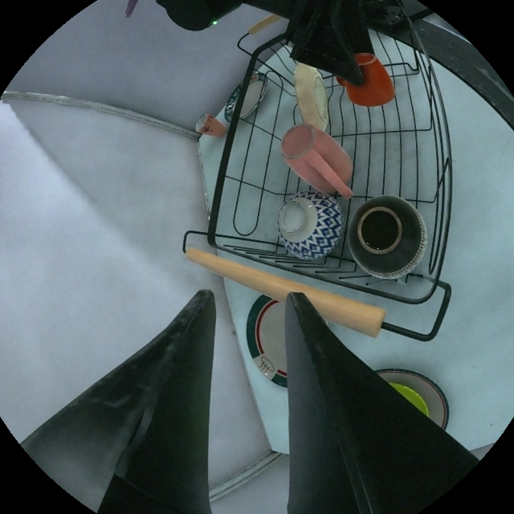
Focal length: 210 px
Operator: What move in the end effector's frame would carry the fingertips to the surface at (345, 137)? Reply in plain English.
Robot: Using the gripper's own axes, the move from the fingertips to the surface at (345, 137) is 166mm to the right, 165mm up and 301mm forward.
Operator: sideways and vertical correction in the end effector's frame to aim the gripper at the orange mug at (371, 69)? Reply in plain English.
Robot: To center the orange mug at (371, 69) on the tool axis, the gripper moves 127mm to the right and 202mm up.
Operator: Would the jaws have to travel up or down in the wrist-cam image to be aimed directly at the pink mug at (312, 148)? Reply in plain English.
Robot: Up in the wrist-cam view.
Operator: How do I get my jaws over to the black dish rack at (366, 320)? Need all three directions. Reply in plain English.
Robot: It needs 67mm to the right, 19mm down and 26mm forward.
